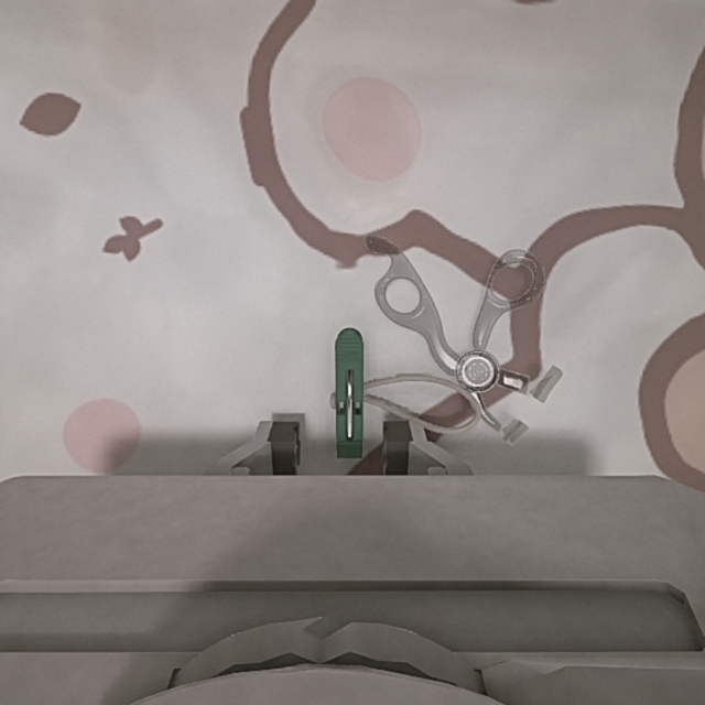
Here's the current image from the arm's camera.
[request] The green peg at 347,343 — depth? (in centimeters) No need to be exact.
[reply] From where the picture was taken, the green peg at 347,343 is about 18 cm away.
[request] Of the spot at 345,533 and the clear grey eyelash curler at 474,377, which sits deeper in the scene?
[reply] Ranking the spot at 345,533 and the clear grey eyelash curler at 474,377 by depth, the farther comes out as the clear grey eyelash curler at 474,377.
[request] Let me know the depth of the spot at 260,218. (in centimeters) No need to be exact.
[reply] The depth of the spot at 260,218 is 20 cm.
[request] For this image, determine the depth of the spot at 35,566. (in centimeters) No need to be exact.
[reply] From the viewpoint of this photo, the spot at 35,566 is 10 cm away.
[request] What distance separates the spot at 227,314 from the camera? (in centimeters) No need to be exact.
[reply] Relative to the camera, the spot at 227,314 sits at a depth of 21 cm.
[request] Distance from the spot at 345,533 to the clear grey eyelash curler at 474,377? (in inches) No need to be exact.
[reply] The distance separating the clear grey eyelash curler at 474,377 and the spot at 345,533 is roughly 4 in.
